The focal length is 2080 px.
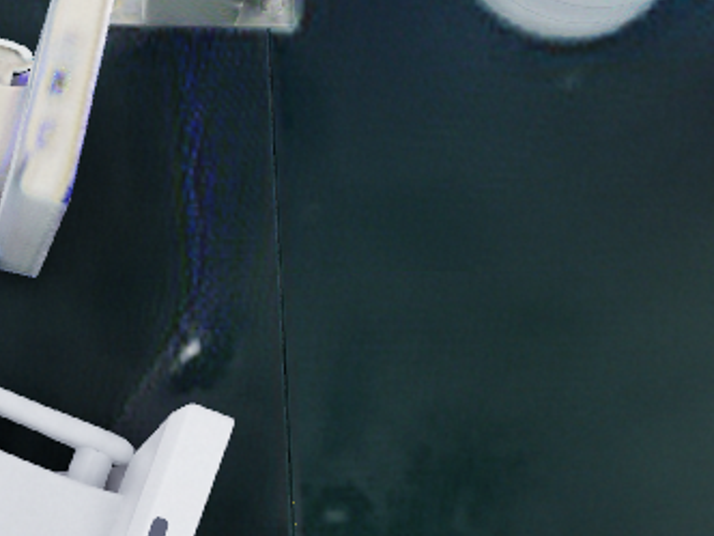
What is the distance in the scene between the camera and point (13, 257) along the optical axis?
90.3 cm

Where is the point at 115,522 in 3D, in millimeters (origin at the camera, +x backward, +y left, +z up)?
(-852, 99, -104)

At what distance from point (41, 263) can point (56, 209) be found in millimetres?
90

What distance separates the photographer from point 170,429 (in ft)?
2.606

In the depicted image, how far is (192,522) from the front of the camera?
0.784m

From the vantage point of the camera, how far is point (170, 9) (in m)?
0.952

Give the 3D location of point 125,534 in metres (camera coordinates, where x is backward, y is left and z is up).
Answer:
(-0.784, 0.087, -0.100)

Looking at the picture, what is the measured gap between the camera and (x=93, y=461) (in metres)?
0.879

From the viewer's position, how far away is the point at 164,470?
0.787 metres

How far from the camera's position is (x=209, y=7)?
95.2 cm

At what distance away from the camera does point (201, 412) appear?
31.29 inches

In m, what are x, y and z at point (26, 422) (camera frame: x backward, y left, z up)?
(-0.880, 0.140, -0.065)

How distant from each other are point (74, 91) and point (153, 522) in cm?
17.2

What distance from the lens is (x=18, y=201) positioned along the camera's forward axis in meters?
0.823
